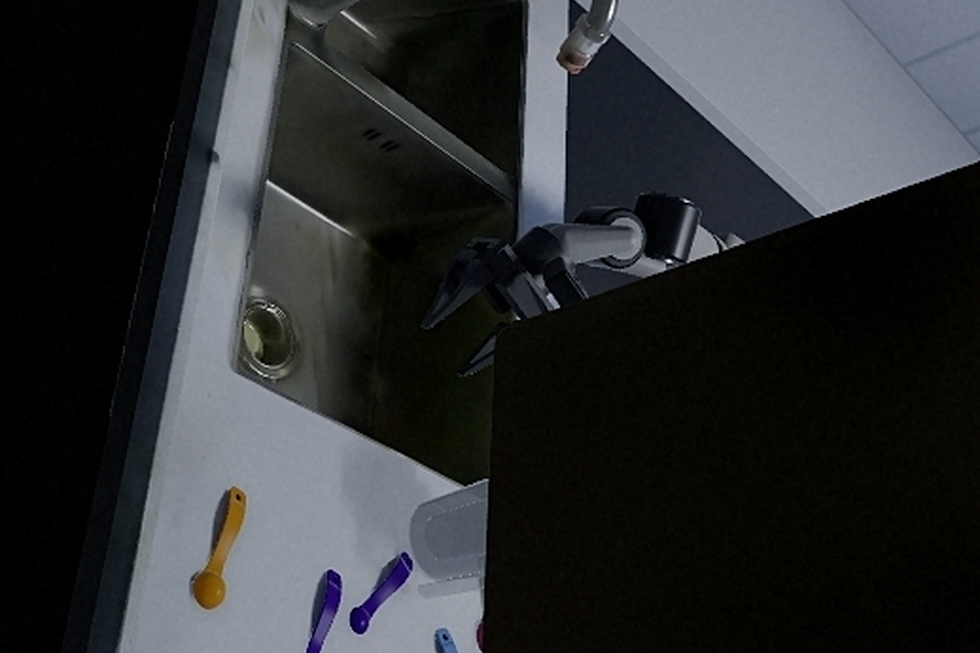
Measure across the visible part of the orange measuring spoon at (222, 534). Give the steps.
True size ≈ 11.0 cm
Opposite edges: (204, 609), (234, 486)
Apparent size = √((234 − 204)² + (609 − 486)²) = 127 px
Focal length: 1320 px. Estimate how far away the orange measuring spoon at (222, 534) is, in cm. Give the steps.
Distance from the camera = focal length × true size / apparent size = 1320 × 11.0 / 127 = 114.3 cm
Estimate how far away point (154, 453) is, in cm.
103.4
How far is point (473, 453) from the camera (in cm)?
145.9
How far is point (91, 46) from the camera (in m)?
2.101
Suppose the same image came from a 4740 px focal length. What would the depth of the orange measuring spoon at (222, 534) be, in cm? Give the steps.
Distance from the camera = focal length × true size / apparent size = 4740 × 11.0 / 127 = 410.6 cm
